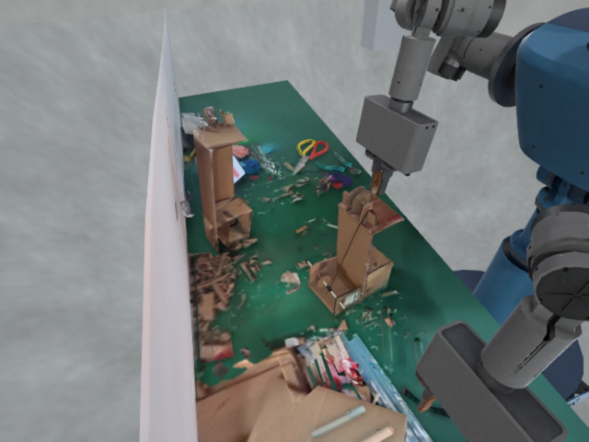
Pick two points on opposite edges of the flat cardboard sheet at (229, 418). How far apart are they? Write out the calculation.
True size ≈ 16.5 cm
Endpoints: (197, 435), (288, 390)
Apparent size = √((288 - 197)² + (435 - 390)²) = 102 px
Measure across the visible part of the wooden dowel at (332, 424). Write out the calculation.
True size ≈ 9.7 cm
Endpoints: (312, 435), (364, 407)
Apparent size = √((364 - 312)² + (435 - 407)²) = 59 px
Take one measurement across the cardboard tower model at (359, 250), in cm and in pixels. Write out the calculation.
True size ≈ 26.2 cm
Endpoints: (329, 309), (384, 202)
Apparent size = √((384 - 329)² + (309 - 202)²) = 120 px
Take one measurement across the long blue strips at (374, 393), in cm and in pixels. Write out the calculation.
True size ≈ 5.9 cm
Endpoints: (364, 401), (391, 383)
Apparent size = √((391 - 364)² + (401 - 383)²) = 32 px
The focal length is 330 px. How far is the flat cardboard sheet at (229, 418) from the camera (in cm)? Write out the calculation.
Depth = focal length · true size / apparent size = 330 · 16.5 / 102 = 53.4 cm
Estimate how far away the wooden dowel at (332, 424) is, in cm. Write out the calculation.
Depth = focal length · true size / apparent size = 330 · 9.7 / 59 = 54.3 cm
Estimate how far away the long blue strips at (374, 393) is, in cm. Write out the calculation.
Depth = focal length · true size / apparent size = 330 · 5.9 / 32 = 60.8 cm
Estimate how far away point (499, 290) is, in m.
0.93
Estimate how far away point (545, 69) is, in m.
0.57
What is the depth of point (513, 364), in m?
0.31
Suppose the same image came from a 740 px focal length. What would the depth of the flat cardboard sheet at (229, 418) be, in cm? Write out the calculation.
Depth = focal length · true size / apparent size = 740 · 16.5 / 102 = 119.7 cm
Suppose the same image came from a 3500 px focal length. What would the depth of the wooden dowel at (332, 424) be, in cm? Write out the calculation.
Depth = focal length · true size / apparent size = 3500 · 9.7 / 59 = 575.4 cm
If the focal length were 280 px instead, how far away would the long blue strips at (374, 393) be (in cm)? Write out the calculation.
Depth = focal length · true size / apparent size = 280 · 5.9 / 32 = 51.6 cm
